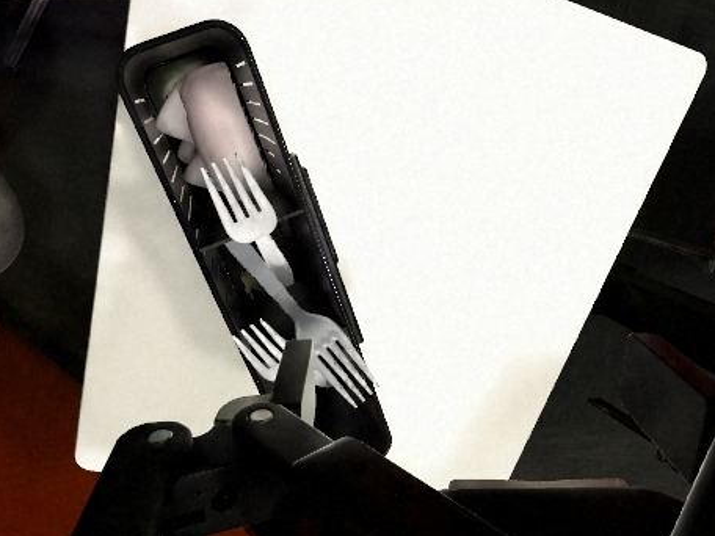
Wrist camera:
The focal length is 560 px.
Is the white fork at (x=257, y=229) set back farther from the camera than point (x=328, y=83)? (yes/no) no
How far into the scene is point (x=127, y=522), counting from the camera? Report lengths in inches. 3.2 inches
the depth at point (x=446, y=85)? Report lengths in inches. 16.1 inches
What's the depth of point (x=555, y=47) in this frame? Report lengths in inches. 16.8 inches
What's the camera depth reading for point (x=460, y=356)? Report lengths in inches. 18.9 inches
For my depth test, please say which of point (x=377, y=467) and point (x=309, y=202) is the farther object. point (x=309, y=202)
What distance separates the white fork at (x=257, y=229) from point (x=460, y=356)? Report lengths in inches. 10.3 inches
